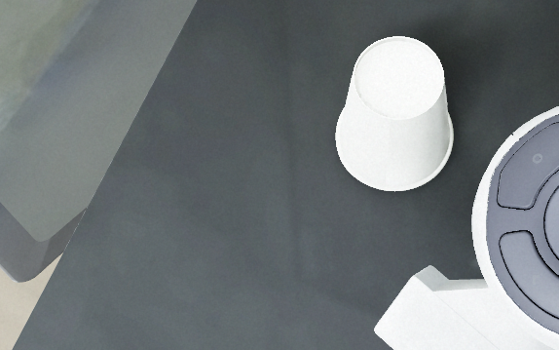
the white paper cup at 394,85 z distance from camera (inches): 31.0
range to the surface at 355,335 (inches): 33.0
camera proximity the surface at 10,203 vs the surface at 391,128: surface at 391,128
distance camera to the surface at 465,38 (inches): 35.6
